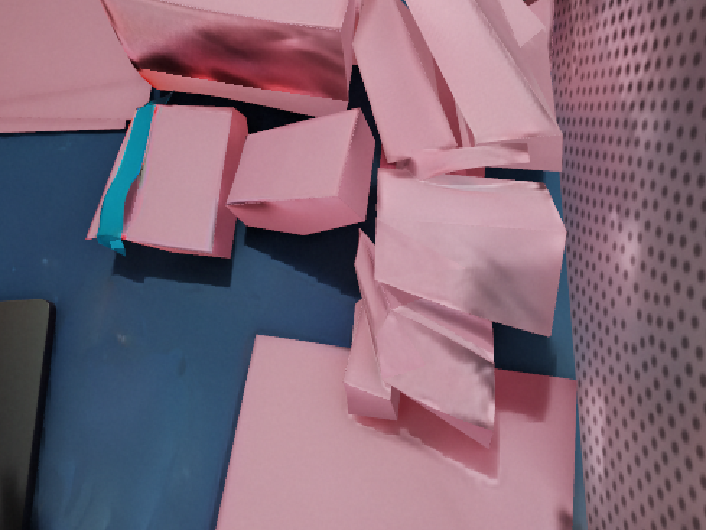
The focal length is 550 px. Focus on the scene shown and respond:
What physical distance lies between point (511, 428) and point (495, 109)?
0.644 feet

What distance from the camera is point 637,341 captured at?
0.269m

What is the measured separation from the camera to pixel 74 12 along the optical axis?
457 mm

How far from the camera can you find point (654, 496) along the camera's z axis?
0.251 metres

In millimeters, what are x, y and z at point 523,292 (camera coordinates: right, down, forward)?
(87, 14, 276)

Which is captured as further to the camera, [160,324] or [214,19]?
[160,324]

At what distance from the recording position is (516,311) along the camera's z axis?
0.915 feet

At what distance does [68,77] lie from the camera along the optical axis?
44.0 cm

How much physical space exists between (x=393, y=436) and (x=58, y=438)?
221 millimetres

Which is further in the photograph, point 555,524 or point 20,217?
point 20,217

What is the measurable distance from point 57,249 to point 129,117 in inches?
4.43

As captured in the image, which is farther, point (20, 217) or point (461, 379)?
point (20, 217)

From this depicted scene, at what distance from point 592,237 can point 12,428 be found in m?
0.388

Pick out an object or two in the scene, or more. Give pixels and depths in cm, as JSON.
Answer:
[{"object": "pink sheet", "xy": [127, 93], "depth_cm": 43.2}, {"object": "pink rectangular block", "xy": [145, 188], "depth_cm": 37.9}, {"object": "pink box", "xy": [309, 161], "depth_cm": 32.9}]

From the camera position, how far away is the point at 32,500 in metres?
0.362

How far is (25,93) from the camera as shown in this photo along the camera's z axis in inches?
17.33

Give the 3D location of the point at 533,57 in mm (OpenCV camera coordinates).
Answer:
(103, -118, 304)

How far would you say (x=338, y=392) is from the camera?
1.181 ft
